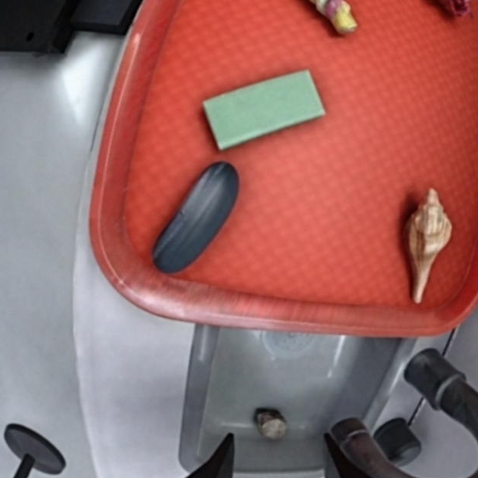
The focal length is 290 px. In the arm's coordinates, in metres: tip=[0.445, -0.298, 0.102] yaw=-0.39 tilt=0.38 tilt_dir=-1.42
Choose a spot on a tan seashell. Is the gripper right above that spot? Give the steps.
Tan seashell: pixel (421, 233)
Going straight down, the gripper lands at: (248, 326)
Error right in the picture ≈ 0.104 m
Error up in the picture ≈ 0.098 m
Picture right, in the arm's axes = (cos(yaw), sin(yaw)) = (cos(-0.39), sin(-0.39)) = (0.925, -0.380)
Picture up, in the arm's axes = (-sin(yaw), cos(yaw)) = (0.380, 0.925)
Move = error right * picture right + error up * picture up = 0.104 * (0.925, -0.380) + 0.098 * (0.380, 0.925) = (0.133, 0.051) m
New position = tip + move = (0.445, -0.298) + (0.133, 0.051) = (0.578, -0.247) m
Length of the move = sqrt(0.133^2 + 0.051^2) = 0.142 m
Lined up (within 0.02 m)? 0.142 >= 0.02, so no
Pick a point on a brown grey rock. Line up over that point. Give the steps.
Brown grey rock: pixel (275, 427)
Going straight down, the gripper lands at: (248, 326)
Error right in the picture ≈ 0.019 m
Error up in the picture ≈ -0.114 m
Picture right, in the arm's axes = (cos(yaw), sin(yaw)) = (cos(-0.39), sin(-0.39)) = (0.925, -0.380)
Picture up, in the arm's axes = (-sin(yaw), cos(yaw)) = (0.380, 0.925)
Move = error right * picture right + error up * picture up = 0.019 * (0.925, -0.380) + (-0.114) * (0.380, 0.925) = (-0.026, -0.113) m
New position = tip + move = (0.445, -0.298) + (-0.026, -0.113) = (0.419, -0.411) m
Length of the move = sqrt((-0.026)^2 + (-0.113)^2) = 0.116 m
Lined up before moving (within 0.02 m)? 0.116 >= 0.02, so no
